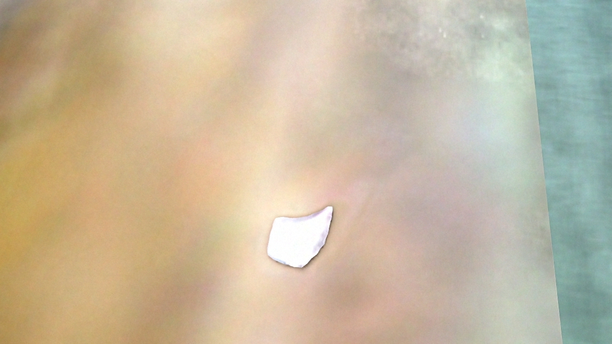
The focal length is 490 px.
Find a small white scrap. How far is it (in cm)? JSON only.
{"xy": [296, 244], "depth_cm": 81.2}
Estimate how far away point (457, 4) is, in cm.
103.7
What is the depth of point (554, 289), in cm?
78.8
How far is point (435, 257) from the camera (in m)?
0.811
